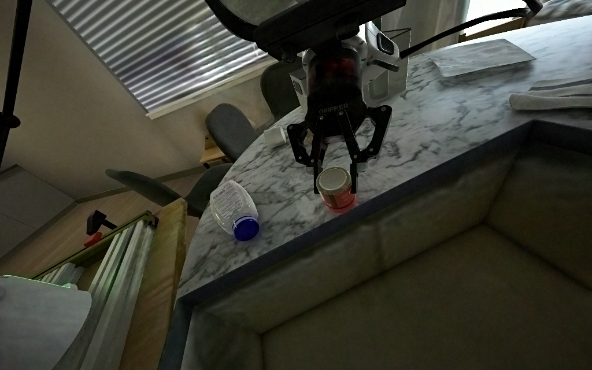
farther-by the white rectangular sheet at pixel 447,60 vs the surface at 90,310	7.8 inches
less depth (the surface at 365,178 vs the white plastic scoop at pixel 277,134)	the surface at 365,178
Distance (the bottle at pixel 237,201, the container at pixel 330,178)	6.4 inches
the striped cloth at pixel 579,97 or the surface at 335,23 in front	the surface at 335,23
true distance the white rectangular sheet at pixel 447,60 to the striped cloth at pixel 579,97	12.5 inches
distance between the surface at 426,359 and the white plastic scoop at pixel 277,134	17.1 inches
